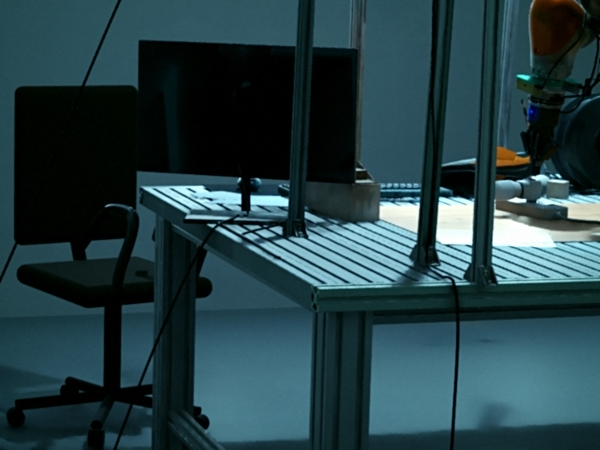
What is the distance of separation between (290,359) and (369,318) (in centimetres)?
271.0

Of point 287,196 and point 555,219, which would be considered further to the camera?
point 287,196

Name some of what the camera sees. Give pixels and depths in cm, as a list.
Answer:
- white bulb holder [533,191]: 408.3 cm

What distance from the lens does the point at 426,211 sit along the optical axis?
3.35m

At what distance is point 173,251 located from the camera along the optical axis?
14.266 ft

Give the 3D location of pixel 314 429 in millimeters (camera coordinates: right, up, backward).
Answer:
(28, -389, -3228)

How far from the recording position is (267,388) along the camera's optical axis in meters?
5.43

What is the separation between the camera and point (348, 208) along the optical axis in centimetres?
392.2

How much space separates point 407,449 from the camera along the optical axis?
4.77 m

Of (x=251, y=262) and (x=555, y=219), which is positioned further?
(x=555, y=219)

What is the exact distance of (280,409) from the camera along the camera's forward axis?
5170 mm

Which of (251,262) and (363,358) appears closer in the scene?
(363,358)

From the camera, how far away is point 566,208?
4037 millimetres

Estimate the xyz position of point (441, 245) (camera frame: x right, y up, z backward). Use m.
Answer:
(0.300, -0.044, -3.604)

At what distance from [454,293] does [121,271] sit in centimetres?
162.3

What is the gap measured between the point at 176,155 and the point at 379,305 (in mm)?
1048

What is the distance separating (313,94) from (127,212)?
0.79 meters

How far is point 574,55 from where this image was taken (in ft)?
13.06
